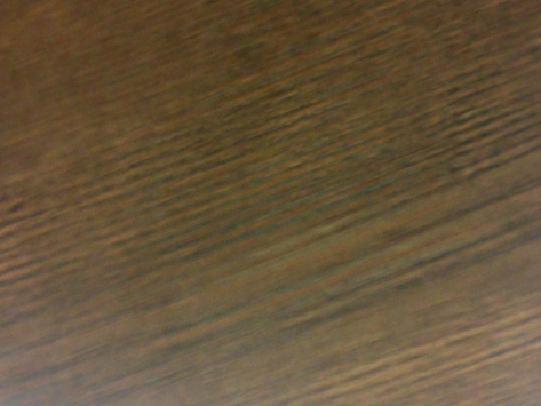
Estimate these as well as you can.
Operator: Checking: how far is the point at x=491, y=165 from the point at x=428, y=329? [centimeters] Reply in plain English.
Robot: Approximately 4.2 centimetres.
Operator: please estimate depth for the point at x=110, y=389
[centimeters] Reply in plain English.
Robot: The camera is 20.8 centimetres from the point at x=110, y=389.
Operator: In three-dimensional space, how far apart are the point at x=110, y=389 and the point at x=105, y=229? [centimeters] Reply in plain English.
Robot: Straight line: 3.9 centimetres.
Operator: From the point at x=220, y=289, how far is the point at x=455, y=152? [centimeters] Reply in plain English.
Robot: roughly 6.3 centimetres
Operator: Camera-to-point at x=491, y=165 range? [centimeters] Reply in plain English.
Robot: Depth: 19.8 centimetres.
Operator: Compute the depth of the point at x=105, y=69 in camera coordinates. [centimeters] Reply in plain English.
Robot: 19.5 centimetres, roughly.
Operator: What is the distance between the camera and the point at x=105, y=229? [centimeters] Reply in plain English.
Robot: Somewhere near 20.1 centimetres.
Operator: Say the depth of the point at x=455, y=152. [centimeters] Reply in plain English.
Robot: The point at x=455, y=152 sits about 19.7 centimetres away.
